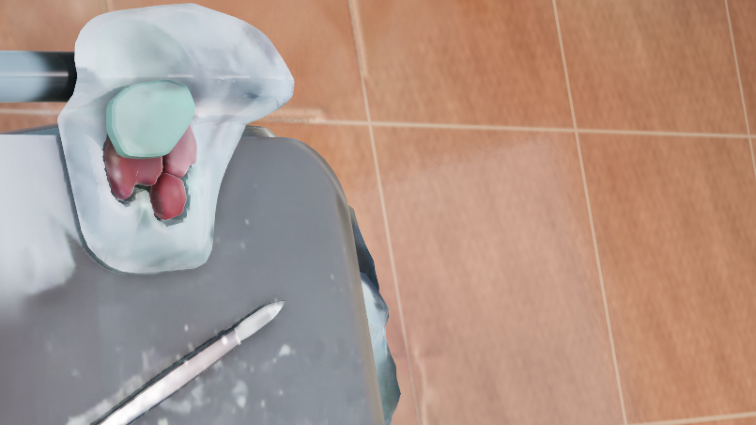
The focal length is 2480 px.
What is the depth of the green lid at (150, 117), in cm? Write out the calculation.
Real span ~ 4.1 cm
Edge pixels: (150, 81), (150, 157)
Apparent span = 157 - 81 = 76 px
Distance from the camera = focal length * real span / apparent span = 2480 * 4.1 / 76 = 133.8 cm
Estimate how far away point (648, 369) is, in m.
3.17
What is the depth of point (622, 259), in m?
3.17
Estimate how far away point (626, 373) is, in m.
3.14
